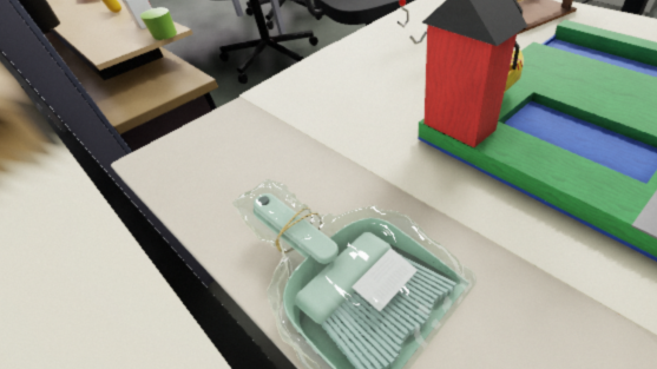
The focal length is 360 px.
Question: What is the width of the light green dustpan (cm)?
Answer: ~13.9 cm

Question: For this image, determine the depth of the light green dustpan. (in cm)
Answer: ~26.9 cm

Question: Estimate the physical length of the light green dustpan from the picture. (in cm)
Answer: ~21.1 cm

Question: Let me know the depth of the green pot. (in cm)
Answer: ~104.5 cm

